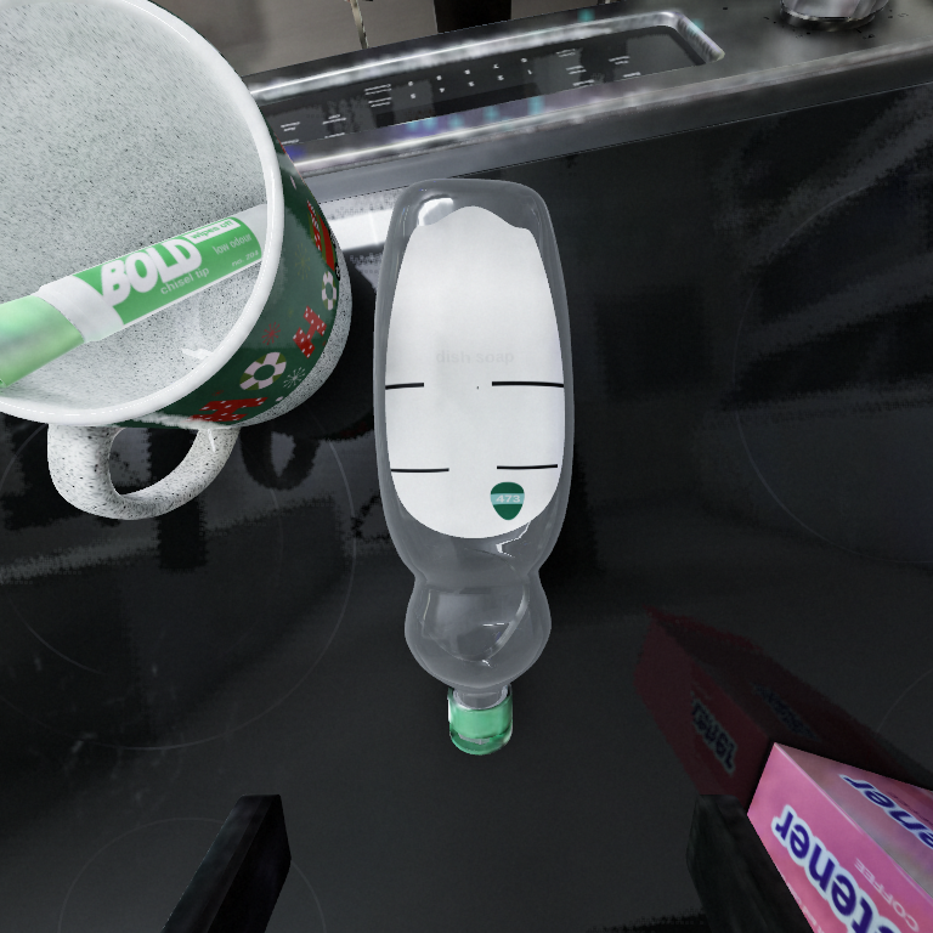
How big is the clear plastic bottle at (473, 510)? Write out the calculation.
Real size ≈ 21.2 cm
Endpoints: (473, 178), (473, 709)
Size in pixels = 709 − 178 = 531 px
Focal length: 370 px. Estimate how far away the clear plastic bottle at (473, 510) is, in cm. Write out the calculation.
Distance from the camera = focal length × real size / size in pixels = 370 × 21.2 / 531 = 14.8 cm
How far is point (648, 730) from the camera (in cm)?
20.3
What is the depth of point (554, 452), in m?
0.151
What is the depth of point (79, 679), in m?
0.199
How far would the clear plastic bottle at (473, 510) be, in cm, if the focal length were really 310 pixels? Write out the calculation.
Distance from the camera = focal length × real size / size in pixels = 310 × 21.2 / 531 = 12.4 cm
